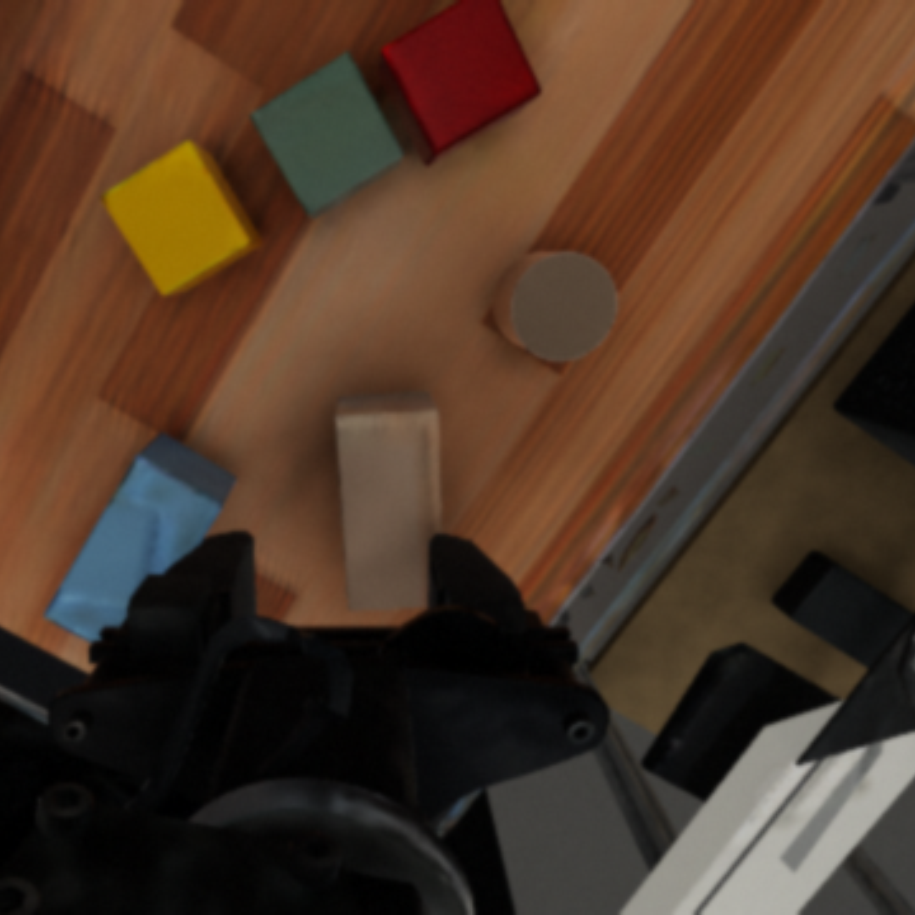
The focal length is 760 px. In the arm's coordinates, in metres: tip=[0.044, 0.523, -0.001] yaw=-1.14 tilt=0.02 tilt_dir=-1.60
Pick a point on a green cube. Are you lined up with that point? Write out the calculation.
Green cube: pixel (334, 128)
Going straight down, the gripper lands at: (343, 541)
Gap right in the picture ≈ -0.001 m
Gap up in the picture ≈ 0.111 m
Picture right, in the arm's axes = (cos(yaw), sin(yaw)) = (cos(-1.14), sin(-1.14)) = (0.418, -0.909)
Picture up, in the arm's axes = (-sin(yaw), cos(yaw)) = (0.909, 0.418)
Move = gap right · picture right + gap up · picture up = -0.001 · (0.418, -0.909) + 0.111 · (0.909, 0.418) = (0.100, 0.047) m
New position = tip + move = (0.044, 0.523) + (0.100, 0.047) = (0.144, 0.570) m
Distance to move = √(0.100² + 0.047²) = 0.110 m
Lined up (within 0.02 m)? 0.110 ≥ 0.02, so no
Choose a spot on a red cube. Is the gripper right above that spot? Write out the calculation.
Red cube: pixel (448, 82)
Going straight down, the gripper lands at: (343, 541)
Gap right in the picture ≈ 0.028 m
Gap up in the picture ≈ 0.123 m
Picture right, in the arm's axes = (cos(yaw), sin(yaw)) = (cos(-1.14), sin(-1.14)) = (0.418, -0.909)
Picture up, in the arm's axes = (-sin(yaw), cos(yaw)) = (0.909, 0.418)
Move = gap right · picture right + gap up · picture up = 0.028 · (0.418, -0.909) + 0.123 · (0.909, 0.418) = (0.124, 0.026) m
New position = tip + move = (0.044, 0.523) + (0.124, 0.026) = (0.168, 0.549) m
Distance to move = √(0.124² + 0.026²) = 0.127 m
Lined up (within 0.02 m)? 0.127 ≥ 0.02, so no
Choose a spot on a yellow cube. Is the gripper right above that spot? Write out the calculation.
Yellow cube: pixel (196, 227)
Going straight down, the gripper lands at: (343, 541)
Gap right in the picture ≈ -0.037 m
Gap up in the picture ≈ 0.087 m
Picture right, in the arm's axes = (cos(yaw), sin(yaw)) = (cos(-1.14), sin(-1.14)) = (0.418, -0.909)
Picture up, in the arm's axes = (-sin(yaw), cos(yaw)) = (0.909, 0.418)
Move = gap right · picture right + gap up · picture up = -0.037 · (0.418, -0.909) + 0.087 · (0.909, 0.418) = (0.064, 0.070) m
New position = tip + move = (0.044, 0.523) + (0.064, 0.070) = (0.108, 0.593) m
Distance to move = √(0.064² + 0.070²) = 0.095 m
Lined up (within 0.02 m)? 0.095 ≥ 0.02, so no
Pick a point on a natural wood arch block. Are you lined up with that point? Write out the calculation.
Natural wood arch block: pixel (395, 501)
Going straight down, the gripper lands at: (343, 541)
Gap right in the picture ≈ 0.015 m
Gap up in the picture ≈ 0.012 m
Picture right, in the arm's axes = (cos(yaw), sin(yaw)) = (cos(-1.14), sin(-1.14)) = (0.418, -0.909)
Picture up, in the arm's axes = (-sin(yaw), cos(yaw)) = (0.909, 0.418)
Move = gap right · picture right + gap up · picture up = 0.015 · (0.418, -0.909) + 0.012 · (0.909, 0.418) = (0.017, -0.009) m
New position = tip + move = (0.044, 0.523) + (0.017, -0.009) = (0.061, 0.514) m
Distance to move = √(0.017² + (-0.009)²) = 0.019 m
Lined up (within 0.02 m)? 0.019 < 0.02, so yes
